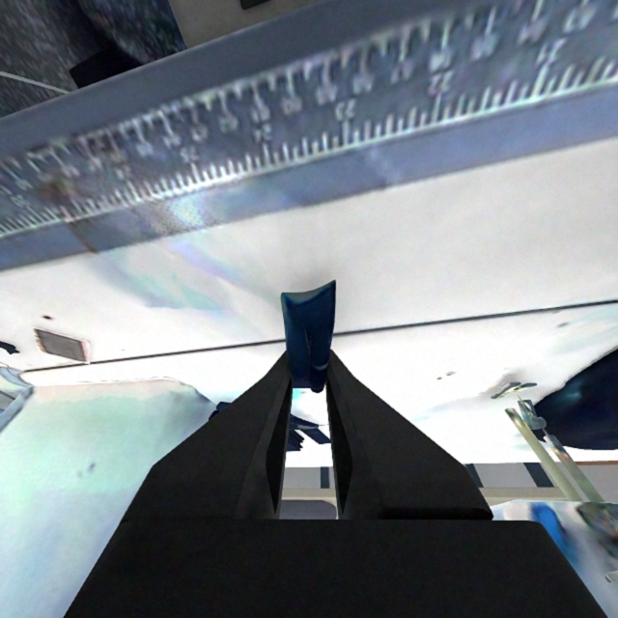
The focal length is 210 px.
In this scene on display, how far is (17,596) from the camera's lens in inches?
4.17

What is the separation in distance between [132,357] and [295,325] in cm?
15.0

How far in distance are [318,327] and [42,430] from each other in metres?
0.24

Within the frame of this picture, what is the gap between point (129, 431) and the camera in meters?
0.16

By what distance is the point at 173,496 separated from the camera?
35mm

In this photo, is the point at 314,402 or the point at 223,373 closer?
the point at 223,373

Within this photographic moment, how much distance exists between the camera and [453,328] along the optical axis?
0.13 metres

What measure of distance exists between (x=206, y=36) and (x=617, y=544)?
0.78 m

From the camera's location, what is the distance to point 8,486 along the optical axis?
0.14 metres

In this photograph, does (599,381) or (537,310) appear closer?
(537,310)

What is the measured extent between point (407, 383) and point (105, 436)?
244mm

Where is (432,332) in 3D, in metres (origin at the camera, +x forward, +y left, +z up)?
(0.132, -0.079, -0.015)

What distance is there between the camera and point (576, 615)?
2.5 cm

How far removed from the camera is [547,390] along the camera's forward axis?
0.616 ft

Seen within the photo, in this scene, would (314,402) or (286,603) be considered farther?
(314,402)

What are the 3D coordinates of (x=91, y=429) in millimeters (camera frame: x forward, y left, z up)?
(161, 170, -94)

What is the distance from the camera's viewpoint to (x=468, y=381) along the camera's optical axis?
0.18 metres
